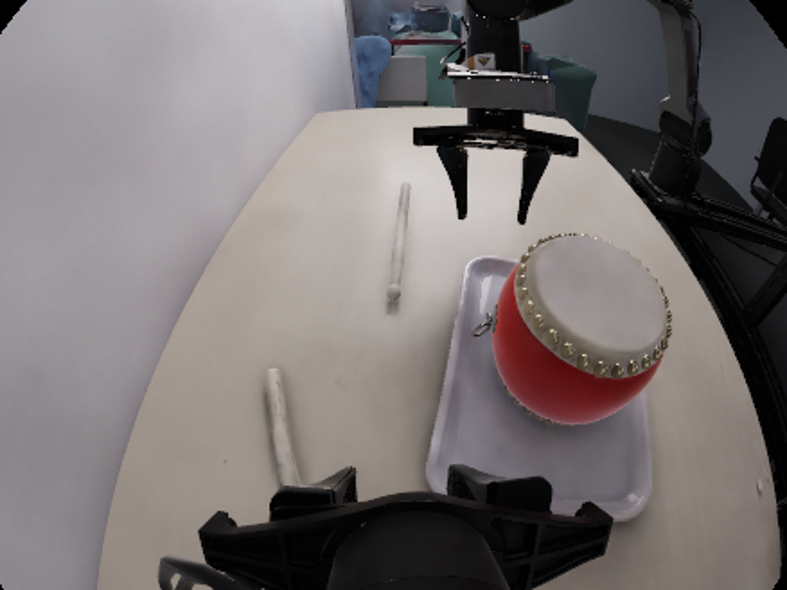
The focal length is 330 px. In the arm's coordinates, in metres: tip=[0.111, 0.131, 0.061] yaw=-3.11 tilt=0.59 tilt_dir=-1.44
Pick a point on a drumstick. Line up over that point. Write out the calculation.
Drumstick: pixel (277, 416)
Spot straight below the gripper: (404, 491)
Offset right in the image ≈ -0.100 m
Offset up in the image ≈ 0.055 m
Image right, in the arm's axes = (cos(yaw), sin(yaw)) = (cos(-3.11), sin(-3.11)) = (-1.000, -0.032)
Image up, in the arm's axes = (-sin(yaw), cos(yaw)) = (0.032, -1.000)
Move = offset right × image right + offset up × image up = -0.100 × (-1.000, -0.032) + 0.055 × (0.032, -1.000) = (0.102, -0.052) m
Target = tip + move = (0.111, 0.131) + (0.102, -0.052) = (0.213, 0.079) m
Distance to move = √(0.102² + (-0.052)²) = 0.114 m
Lined up to begin with (within 0.02 m)? 0.114 ≥ 0.02, so no
